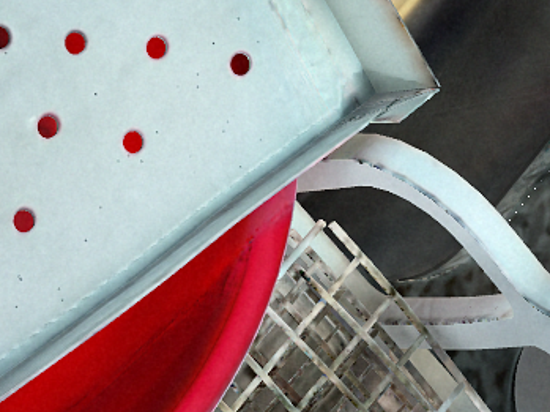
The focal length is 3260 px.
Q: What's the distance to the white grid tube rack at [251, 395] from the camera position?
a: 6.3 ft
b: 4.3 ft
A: b
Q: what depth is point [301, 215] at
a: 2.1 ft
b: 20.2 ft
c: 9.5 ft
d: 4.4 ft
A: d
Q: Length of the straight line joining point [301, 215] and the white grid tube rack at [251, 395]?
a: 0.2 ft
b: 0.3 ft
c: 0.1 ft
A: b
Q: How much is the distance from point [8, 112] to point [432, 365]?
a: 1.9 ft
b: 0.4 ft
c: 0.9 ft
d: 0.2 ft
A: c
